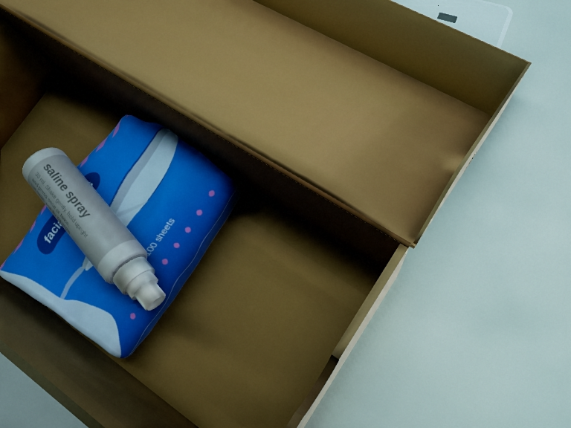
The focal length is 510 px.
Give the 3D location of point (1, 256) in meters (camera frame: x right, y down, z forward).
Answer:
(-0.198, 0.030, 0.359)

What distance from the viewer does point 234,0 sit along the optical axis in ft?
1.227

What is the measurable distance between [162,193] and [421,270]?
165 millimetres

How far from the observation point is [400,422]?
0.295 m

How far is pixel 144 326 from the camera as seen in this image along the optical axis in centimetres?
30.3

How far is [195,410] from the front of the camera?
312mm

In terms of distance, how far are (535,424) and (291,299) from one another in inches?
6.02

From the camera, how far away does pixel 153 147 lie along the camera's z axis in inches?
12.67

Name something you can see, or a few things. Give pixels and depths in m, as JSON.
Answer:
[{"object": "small white spray bottle", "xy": [103, 253], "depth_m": 0.279}]

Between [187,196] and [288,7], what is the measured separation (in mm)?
161

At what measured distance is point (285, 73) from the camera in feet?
1.027

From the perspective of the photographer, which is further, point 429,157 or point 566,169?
point 566,169

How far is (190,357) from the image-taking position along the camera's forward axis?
0.321 metres

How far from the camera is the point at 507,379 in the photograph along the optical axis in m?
0.293

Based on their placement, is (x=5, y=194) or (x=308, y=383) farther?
(x=5, y=194)

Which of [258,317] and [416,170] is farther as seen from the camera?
[258,317]

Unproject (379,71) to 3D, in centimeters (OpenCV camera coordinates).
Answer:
(6.2, -9.5, 34.1)
